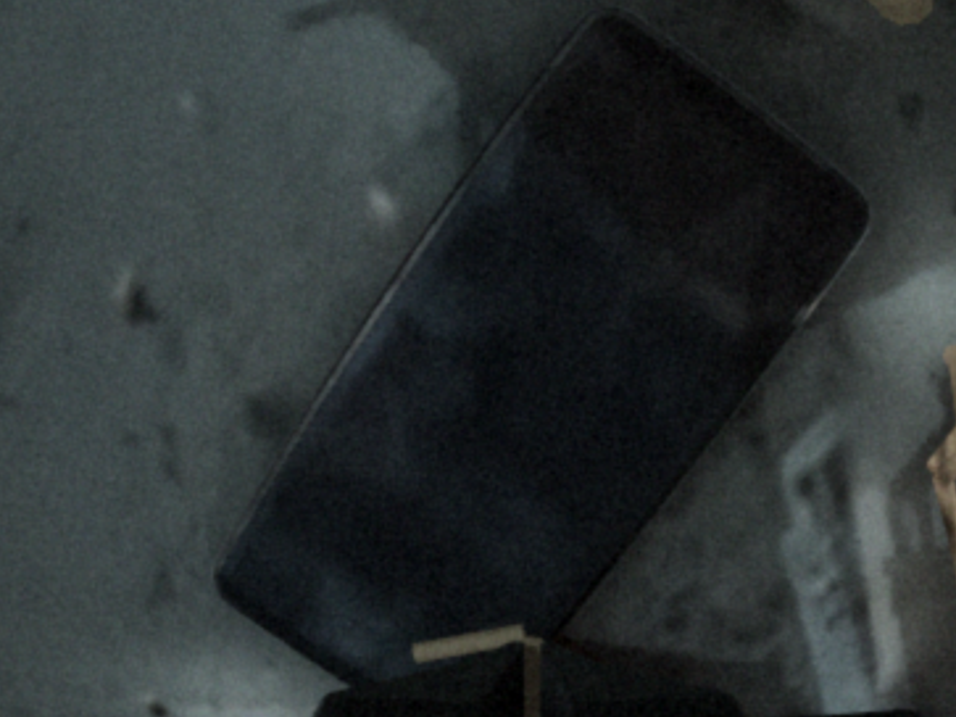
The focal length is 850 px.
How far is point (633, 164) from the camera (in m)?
0.173
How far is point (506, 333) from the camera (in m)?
0.182
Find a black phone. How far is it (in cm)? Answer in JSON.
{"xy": [675, 280], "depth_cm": 17.8}
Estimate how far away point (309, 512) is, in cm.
19.2
